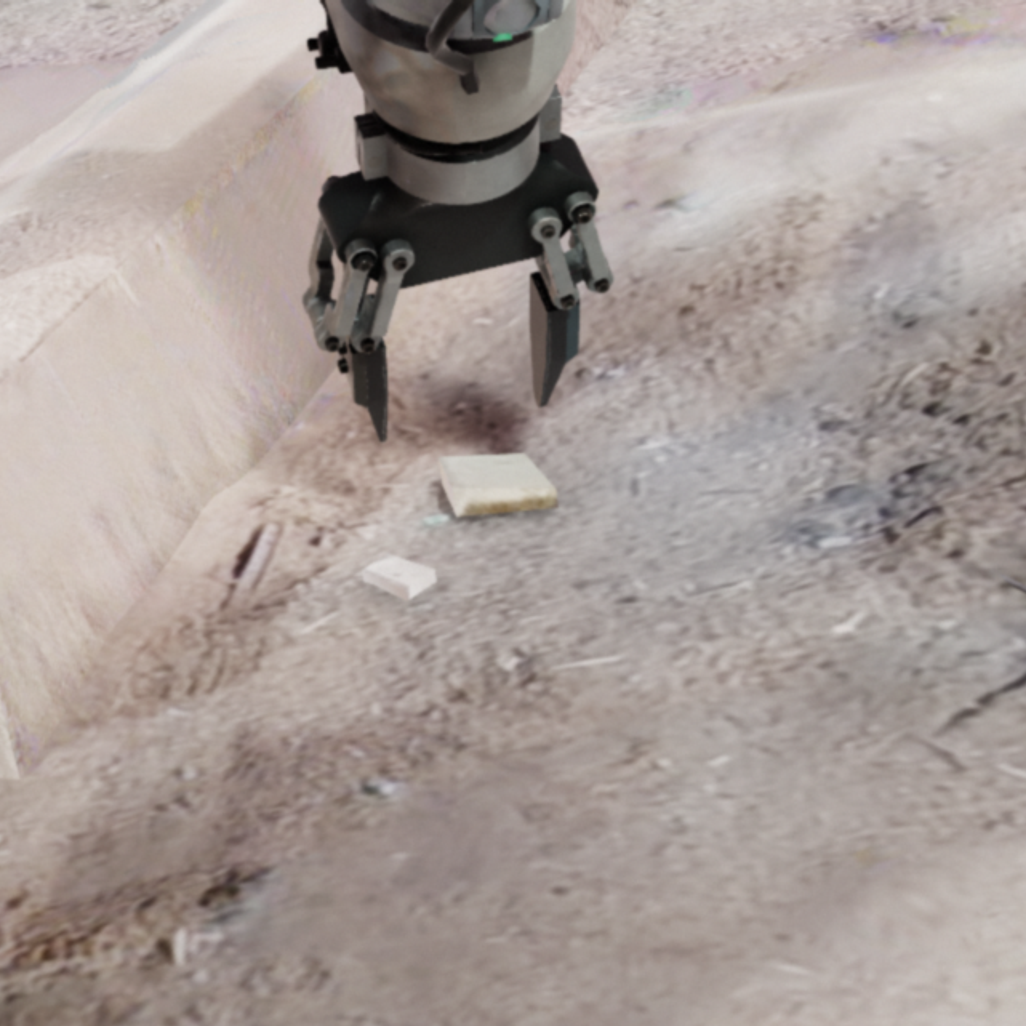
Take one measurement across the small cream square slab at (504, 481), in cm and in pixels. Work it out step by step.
True size ≈ 3.9 cm
Edge pixels: (443, 487), (545, 478)
Size in the image = sqrt((545 - 443)^2 + (487 - 478)^2) = 102 px
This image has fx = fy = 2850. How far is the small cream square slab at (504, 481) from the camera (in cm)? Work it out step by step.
Distance from the camera = focal length * true size / size in the image = 2850 * 3.9 / 102 = 109.0 cm
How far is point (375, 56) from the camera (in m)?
0.88
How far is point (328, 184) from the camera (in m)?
0.97
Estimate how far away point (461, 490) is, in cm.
107.0
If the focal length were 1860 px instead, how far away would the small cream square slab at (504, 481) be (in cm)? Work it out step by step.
Distance from the camera = focal length * true size / size in the image = 1860 * 3.9 / 102 = 71.1 cm
